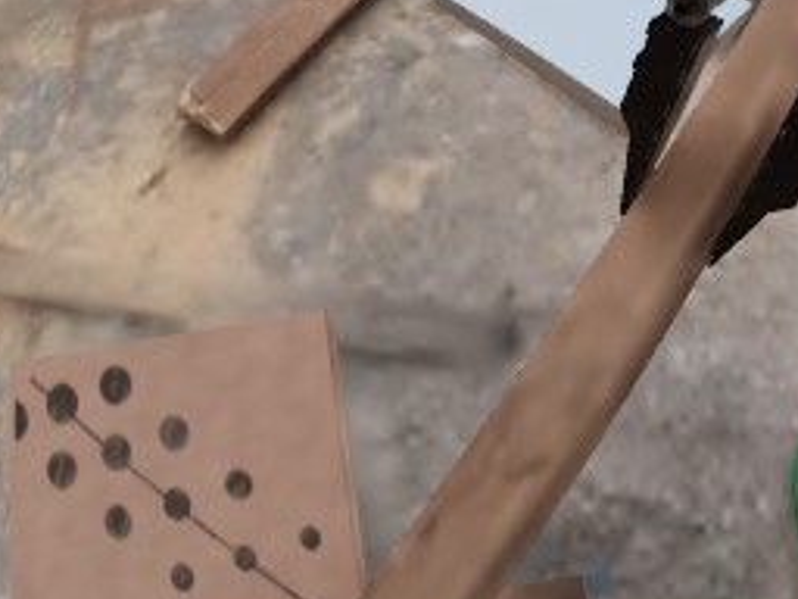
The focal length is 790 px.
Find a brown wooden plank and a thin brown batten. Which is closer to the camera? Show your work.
Brown wooden plank: pixel (257, 522), depth ≈ 22.0 cm
Thin brown batten: pixel (444, 544), depth ≈ 17.1 cm
Depths: 17.1 < 22.0
Closer to the camera: thin brown batten
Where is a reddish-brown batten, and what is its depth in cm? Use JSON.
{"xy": [297, 7], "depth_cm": 41.4}
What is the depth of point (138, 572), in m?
0.21
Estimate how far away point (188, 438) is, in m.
0.23
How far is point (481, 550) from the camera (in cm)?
17.0
